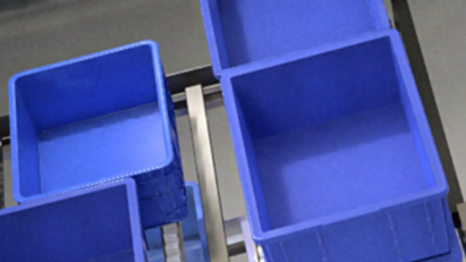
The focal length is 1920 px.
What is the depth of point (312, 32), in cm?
404.9
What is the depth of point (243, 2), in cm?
416.1
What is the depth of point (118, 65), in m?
4.190
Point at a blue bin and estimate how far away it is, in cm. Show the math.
Pixel: (103, 123)
Opposite edges: (11, 154), (176, 130)
Apparent size = sqrt((176 - 11)^2 + (154 - 130)^2) = 167 px
Real size ≈ 36.0 cm
Distance = focal length * real size / apparent size = 1920 * 36.0 / 167 = 413.9 cm
